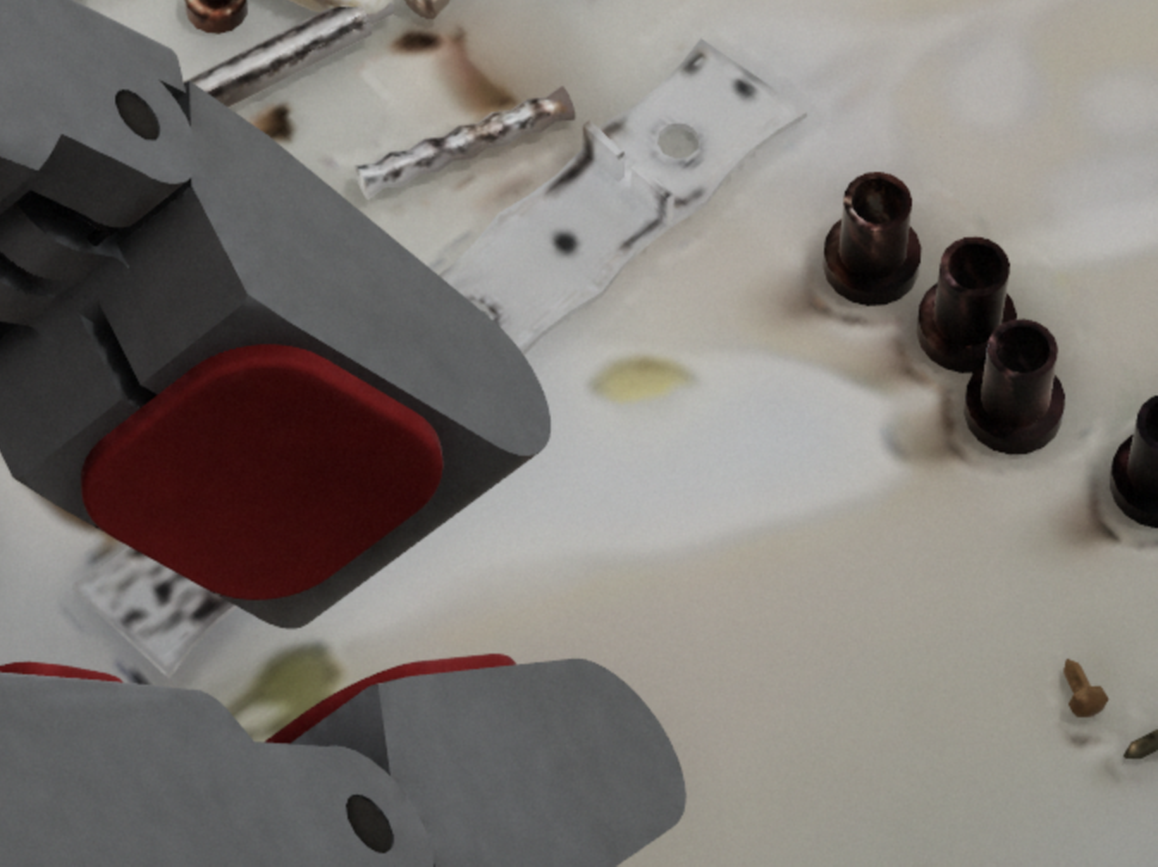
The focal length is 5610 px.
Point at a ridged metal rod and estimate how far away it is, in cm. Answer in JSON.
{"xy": [429, 153], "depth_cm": 65.1}
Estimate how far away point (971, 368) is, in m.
0.636
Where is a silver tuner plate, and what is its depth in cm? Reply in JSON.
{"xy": [558, 258], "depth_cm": 64.5}
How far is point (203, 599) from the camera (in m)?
0.623
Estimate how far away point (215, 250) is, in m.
0.545
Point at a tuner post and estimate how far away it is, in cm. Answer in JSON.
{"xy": [286, 54], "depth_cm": 65.8}
